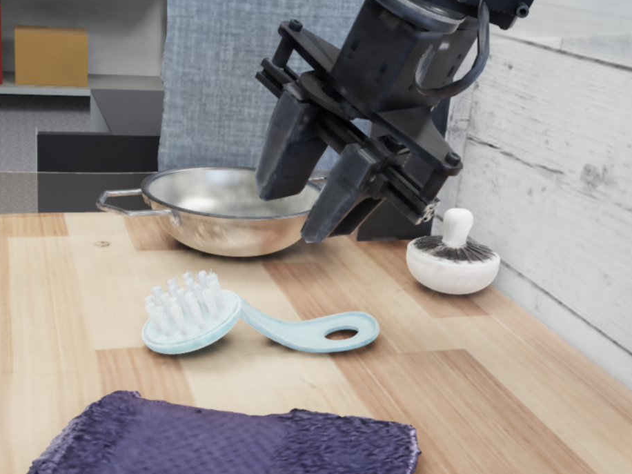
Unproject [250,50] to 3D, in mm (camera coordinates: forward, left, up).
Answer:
(522, 39, 110)

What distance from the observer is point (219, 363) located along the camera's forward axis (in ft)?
1.11

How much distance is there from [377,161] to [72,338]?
0.14m

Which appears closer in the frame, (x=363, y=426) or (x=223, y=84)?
(x=363, y=426)

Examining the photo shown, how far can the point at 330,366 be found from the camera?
34.6 centimetres

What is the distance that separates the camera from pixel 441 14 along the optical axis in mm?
320

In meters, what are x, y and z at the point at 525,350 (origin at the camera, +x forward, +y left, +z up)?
(0.377, -0.089, -0.048)

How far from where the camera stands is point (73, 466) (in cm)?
24.9

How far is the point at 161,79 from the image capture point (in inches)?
20.10

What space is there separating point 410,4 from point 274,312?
148 millimetres

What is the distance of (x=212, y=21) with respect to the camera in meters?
0.51

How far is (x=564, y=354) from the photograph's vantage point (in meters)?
0.38

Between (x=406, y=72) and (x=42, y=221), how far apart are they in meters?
0.24

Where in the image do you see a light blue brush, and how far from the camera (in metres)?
(203, 301), 0.344 metres

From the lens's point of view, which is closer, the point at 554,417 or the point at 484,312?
the point at 554,417

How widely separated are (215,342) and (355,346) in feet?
0.19

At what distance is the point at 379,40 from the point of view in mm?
334

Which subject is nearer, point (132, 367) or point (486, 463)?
point (486, 463)
